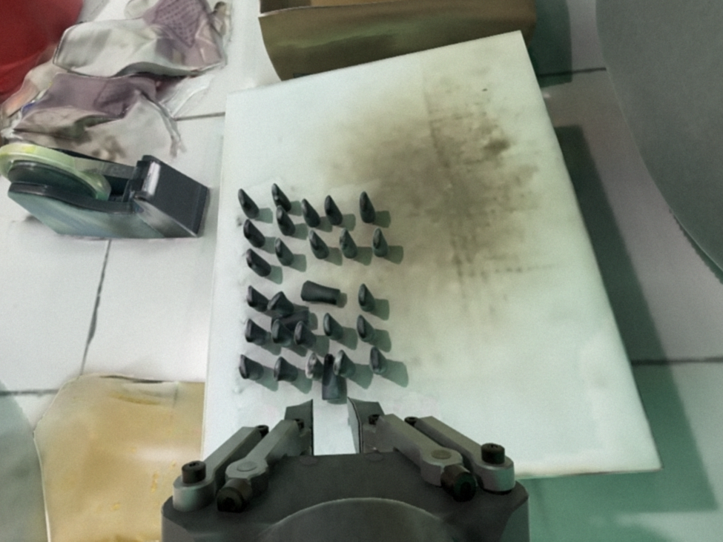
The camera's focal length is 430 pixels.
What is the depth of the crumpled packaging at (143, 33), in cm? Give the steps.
True span ~ 21.6 cm
Endpoints: (57, 45), (232, 22)
Apparent span = sqrt((232 - 57)**2 + (45 - 22)**2) = 177 px
Distance = focal length * true span / apparent span = 430 * 21.6 / 177 = 52.5 cm
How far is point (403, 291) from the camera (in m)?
0.269
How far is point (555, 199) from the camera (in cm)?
27.5
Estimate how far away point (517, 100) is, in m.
0.311
